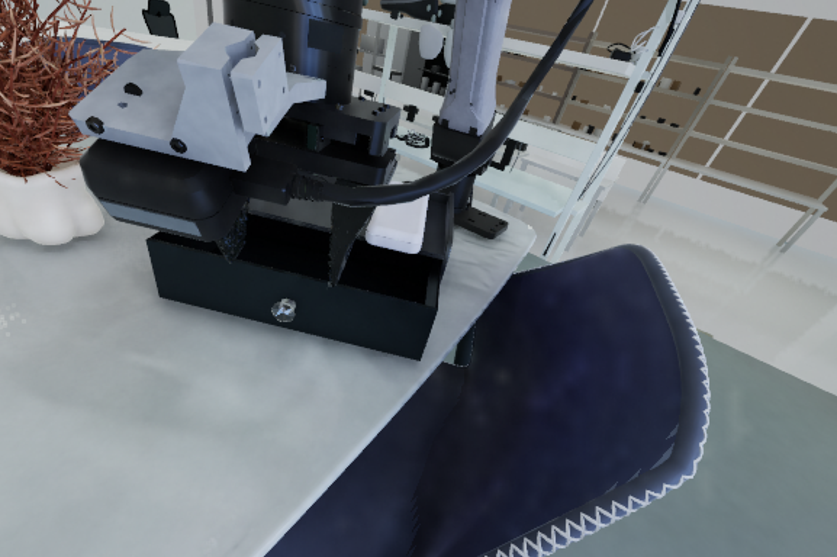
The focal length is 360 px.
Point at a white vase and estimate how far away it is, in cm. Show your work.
Pixel: (10, 197)
Endpoints: (31, 175), (35, 242)
Span in the image = sqrt((35 - 31)^2 + (242 - 175)^2) = 67 px
Real span ≈ 6.2 cm
Distance from the camera = focal length * real span / span in the image = 360 * 6.2 / 67 = 33.3 cm
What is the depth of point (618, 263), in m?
0.38
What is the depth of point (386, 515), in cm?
47.2
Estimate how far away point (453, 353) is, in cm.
141.0
